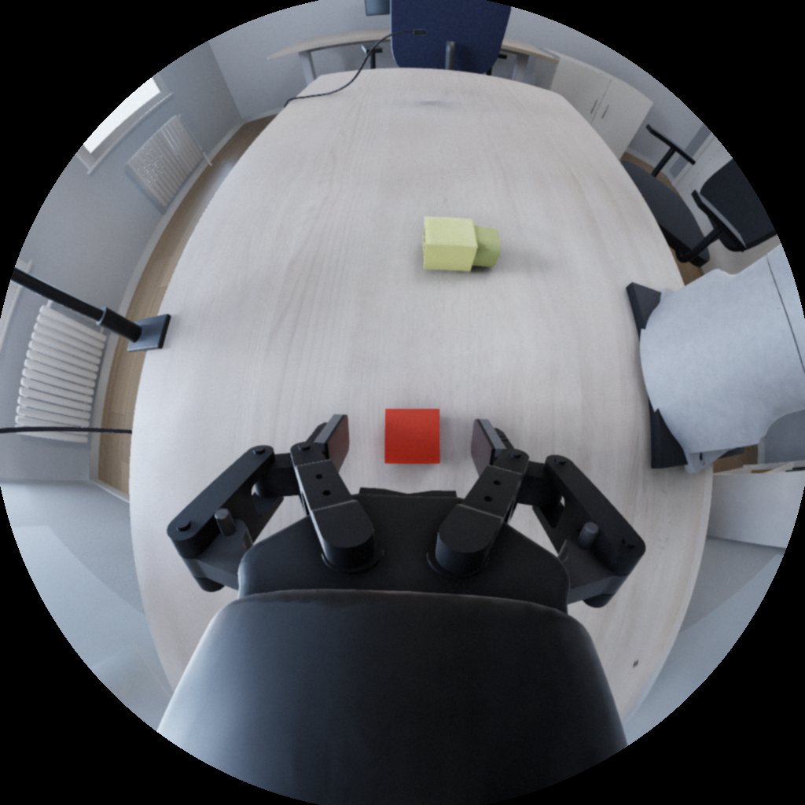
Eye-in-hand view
To line the gripper up with the yellow-green hollow block, it needs to move 0.037 meters to the right.
Your fingertips get to pixel (316, 218) if you move the hand 0.090 meters to the left, 0.158 meters up and 0.120 meters forward.
Measured sideways from the fingers, the position of pixel (520, 303) is 0.084 meters to the right.
Depth-wise, along the approach, the yellow-green hollow block lies in front of the fingers by 0.063 meters.
To line up with pixel (464, 435), the gripper must shift right.
